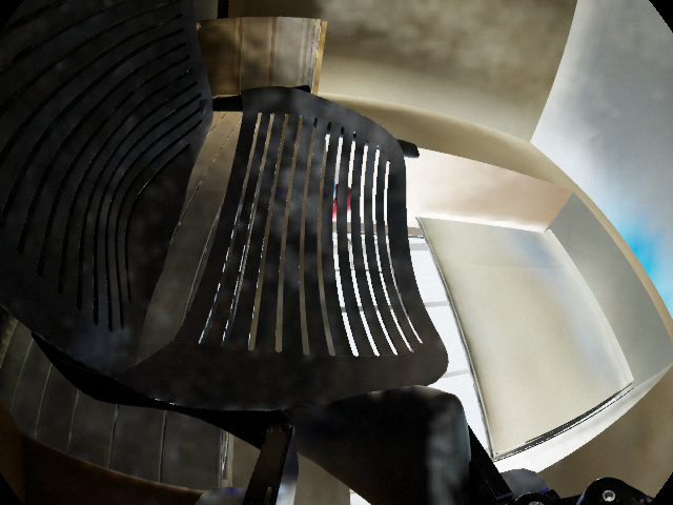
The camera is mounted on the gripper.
Query: Looking at this photo, what's the depth of the black office chair at (111, 251)? Measure in meters.
Result: 0.254 m
Query: Depth estimate for pixel (131, 315), please. Measure in meters.
Result: 0.262 m
Query: Depth estimate for pixel (471, 435), please. Measure in meters.
Result: 0.061 m
Query: Is pixel (240, 308) less than 0.2 m away from where the picture was taken?
Result: no
Query: Pixel (503, 247) is how far from the camera? Measure in meters.
Result: 1.410 m
Query: For this image, determine the depth of pixel (519, 432). Measure in meters.
Result: 0.689 m
